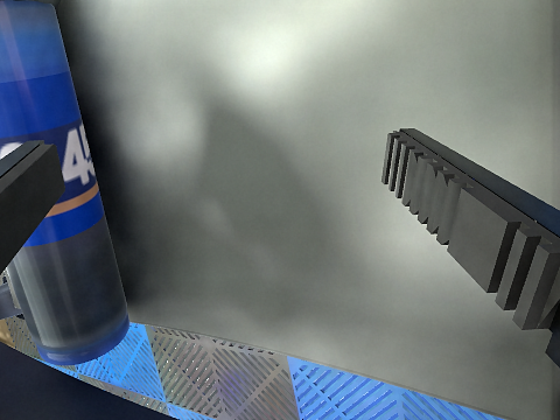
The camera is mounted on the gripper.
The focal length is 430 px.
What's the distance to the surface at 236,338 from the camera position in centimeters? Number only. 25.0
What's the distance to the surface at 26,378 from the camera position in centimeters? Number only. 26.6
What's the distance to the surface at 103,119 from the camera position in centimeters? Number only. 23.5
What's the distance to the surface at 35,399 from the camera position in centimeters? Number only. 24.8
